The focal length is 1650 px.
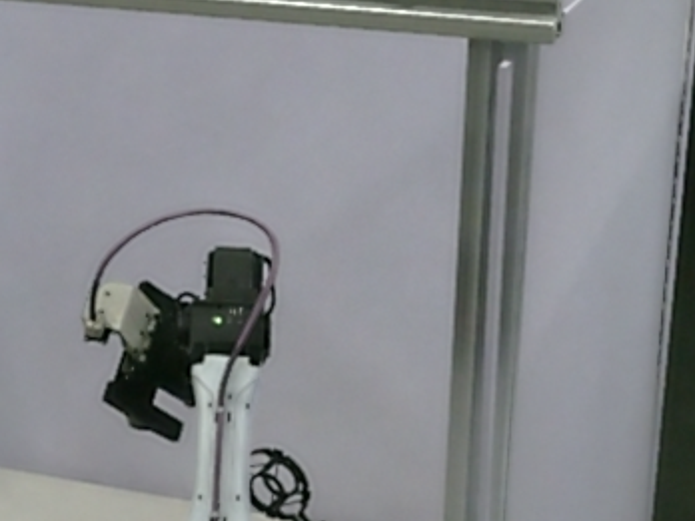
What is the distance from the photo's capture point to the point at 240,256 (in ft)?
5.214

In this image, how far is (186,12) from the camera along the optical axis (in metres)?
1.097

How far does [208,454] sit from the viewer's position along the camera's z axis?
57.48 inches

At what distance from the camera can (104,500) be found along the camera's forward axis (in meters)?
2.479

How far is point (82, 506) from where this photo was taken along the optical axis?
96.80 inches

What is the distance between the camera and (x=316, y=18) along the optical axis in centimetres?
107.1

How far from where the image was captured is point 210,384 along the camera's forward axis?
1.485 m

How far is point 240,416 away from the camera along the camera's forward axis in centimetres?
147.5

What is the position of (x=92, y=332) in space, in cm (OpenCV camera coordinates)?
(-24.5, 6.9, 158.3)

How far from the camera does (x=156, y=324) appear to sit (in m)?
1.652
